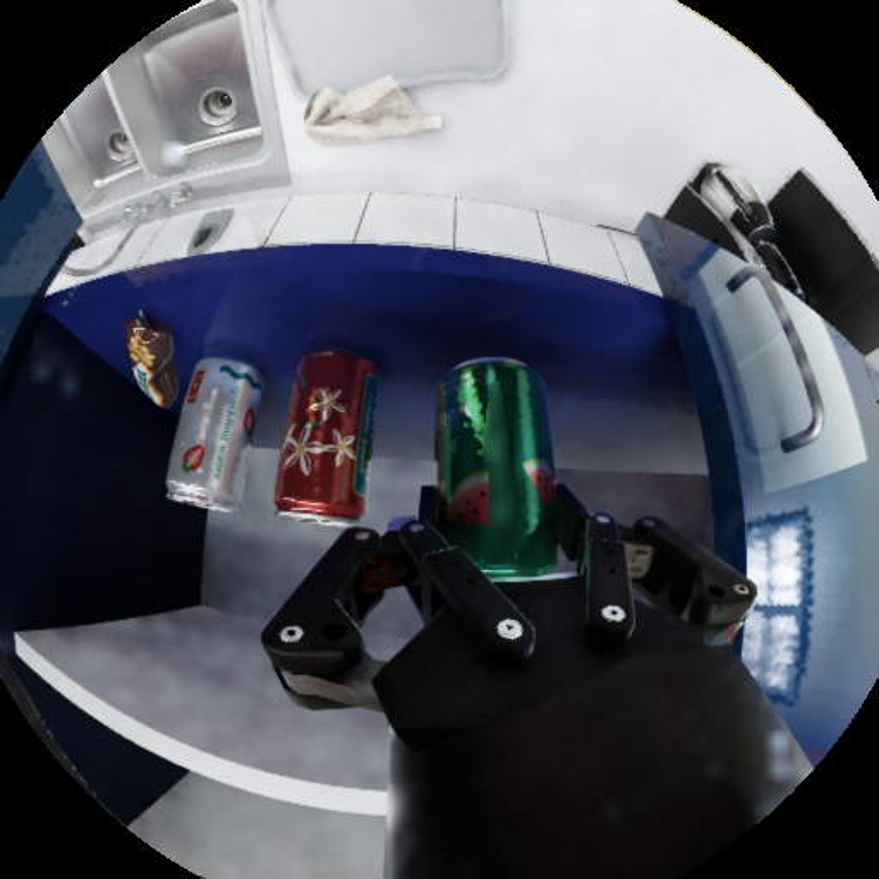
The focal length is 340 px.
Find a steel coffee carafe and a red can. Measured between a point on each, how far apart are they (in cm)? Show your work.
Steel coffee carafe: at (725, 194), depth: about 42.0 cm
Red can: at (337, 409), depth: about 18.7 cm
Difference in the image plane: about 84.7 cm
Depth difference = 42.0 - 18.7 = 23.3 cm
Straight-line distance = sqrt(difference in the image plane^2 + depth difference^2) = sqrt(84.7^2 + 23.3^2) = 87.8 cm
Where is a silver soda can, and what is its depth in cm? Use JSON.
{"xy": [213, 447], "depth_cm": 18.3}
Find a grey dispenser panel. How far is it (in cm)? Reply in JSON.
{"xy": [222, 220], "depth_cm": 46.6}
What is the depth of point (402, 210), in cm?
64.2
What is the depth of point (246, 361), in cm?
21.3
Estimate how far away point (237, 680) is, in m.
0.181
